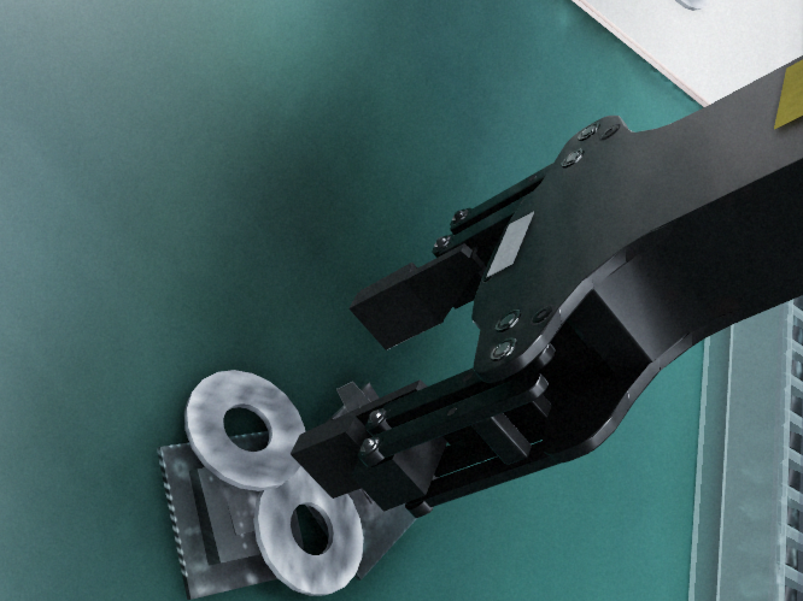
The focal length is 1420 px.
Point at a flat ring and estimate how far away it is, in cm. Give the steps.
Pixel: (230, 470)
Edge pixels: (194, 389), (296, 471)
Size in the image = sqrt((296 - 194)^2 + (471 - 389)^2) = 131 px
Real size: about 3.4 cm
Distance = focal length * real size / size in the image = 1420 * 3.4 / 131 = 36.9 cm
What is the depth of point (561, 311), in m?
0.262
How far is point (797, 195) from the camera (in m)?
0.245
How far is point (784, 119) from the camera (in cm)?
25.5
